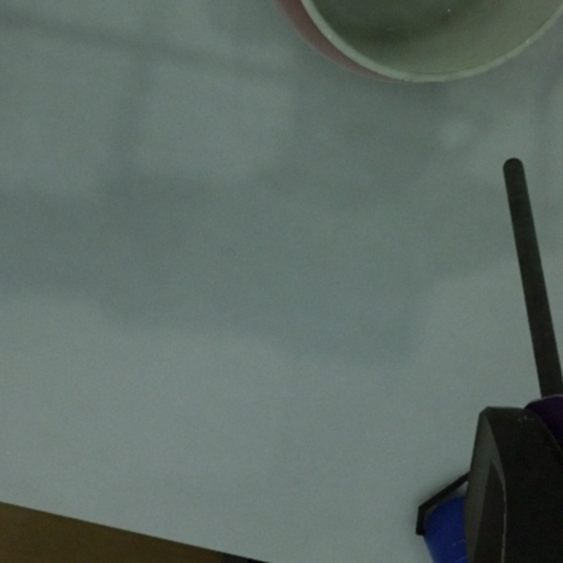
the spot at pixel (558, 99) distance from lens (m): 0.317
closer one (the spot at pixel (356, 212), the spot at pixel (88, 502)): spot at pixel (356, 212)
measured depth of the spot at pixel (240, 330) (m): 0.350
the spot at pixel (529, 279) distance to camera (m): 0.136
depth of the spot at pixel (287, 317) (m): 0.348
